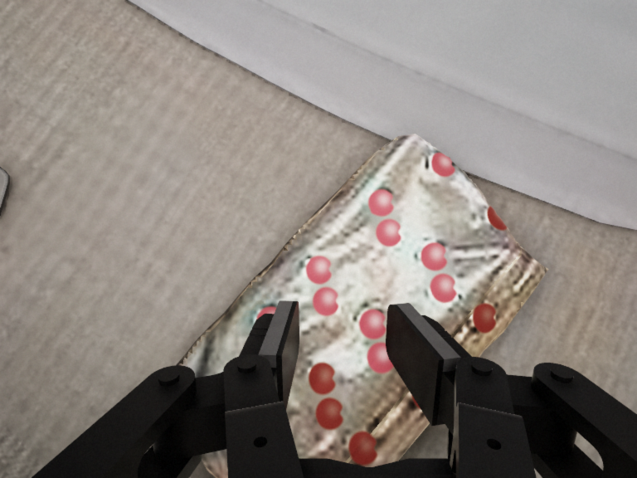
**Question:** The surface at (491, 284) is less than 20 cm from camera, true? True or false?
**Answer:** True.

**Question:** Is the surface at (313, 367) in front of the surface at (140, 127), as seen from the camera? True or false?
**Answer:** True.

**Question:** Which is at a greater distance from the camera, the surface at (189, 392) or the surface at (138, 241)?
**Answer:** The surface at (138, 241).

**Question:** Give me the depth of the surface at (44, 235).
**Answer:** 16.6 cm.

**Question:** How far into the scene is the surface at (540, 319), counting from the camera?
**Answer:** 16.8 cm.

